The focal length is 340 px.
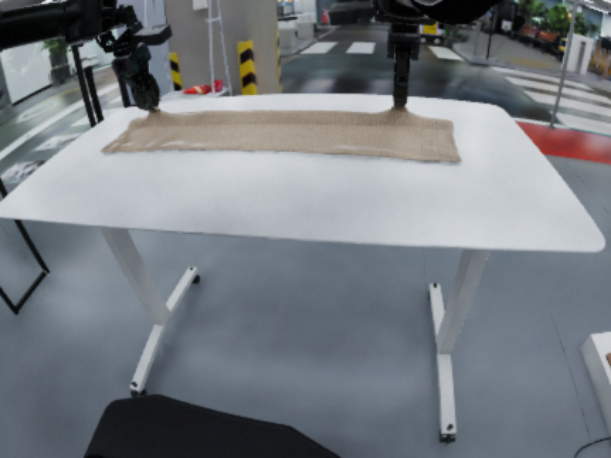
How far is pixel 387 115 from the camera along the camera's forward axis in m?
0.64

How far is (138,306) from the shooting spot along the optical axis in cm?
136.7

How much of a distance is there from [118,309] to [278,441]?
1081 millimetres

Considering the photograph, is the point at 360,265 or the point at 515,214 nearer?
the point at 515,214

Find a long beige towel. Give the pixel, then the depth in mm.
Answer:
(393, 135), 613 mm

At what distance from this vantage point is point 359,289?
4.417ft

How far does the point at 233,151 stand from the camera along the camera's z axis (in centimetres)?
62.1

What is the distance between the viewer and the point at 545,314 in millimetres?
1098

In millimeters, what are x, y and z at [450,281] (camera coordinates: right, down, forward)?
(598, 223, 1320)

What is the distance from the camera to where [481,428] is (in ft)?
2.67

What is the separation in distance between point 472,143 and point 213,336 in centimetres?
109.1

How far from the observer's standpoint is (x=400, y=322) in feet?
3.92

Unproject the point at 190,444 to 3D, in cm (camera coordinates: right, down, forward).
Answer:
(-26.8, 46.0, 61.5)

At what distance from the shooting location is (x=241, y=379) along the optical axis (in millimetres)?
1074

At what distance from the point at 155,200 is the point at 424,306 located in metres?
1.06

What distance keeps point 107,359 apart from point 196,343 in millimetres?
403

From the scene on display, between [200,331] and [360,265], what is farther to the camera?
[360,265]

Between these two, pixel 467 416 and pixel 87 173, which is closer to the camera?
pixel 87 173
